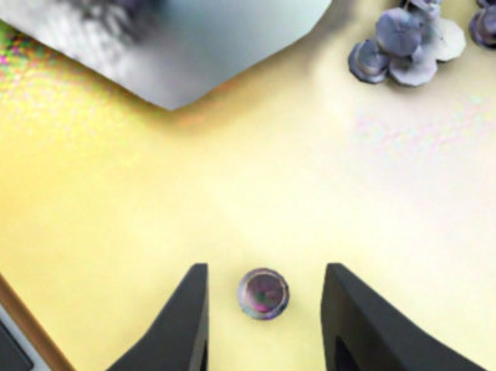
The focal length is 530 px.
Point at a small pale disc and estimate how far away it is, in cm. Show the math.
Pixel: (412, 67)
Opposite edges: (390, 78), (434, 59)
Size in the image = √((434 − 390)² + (78 − 59)²) = 48 px
Actual size ≈ 1.3 cm
Depth = focal length × actual size ÷ size in the image = 530 × 1.3 ÷ 48 = 14.4 cm
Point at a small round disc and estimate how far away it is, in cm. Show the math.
Pixel: (256, 290)
Opposite edges: (242, 278), (284, 310)
Size in the image = √((284 − 242)² + (310 − 278)²) = 53 px
Actual size ≈ 1.3 cm
Depth = focal length × actual size ÷ size in the image = 530 × 1.3 ÷ 53 = 13.0 cm
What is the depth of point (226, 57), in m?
0.136
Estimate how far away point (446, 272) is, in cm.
13.6
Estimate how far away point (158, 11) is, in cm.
13.5
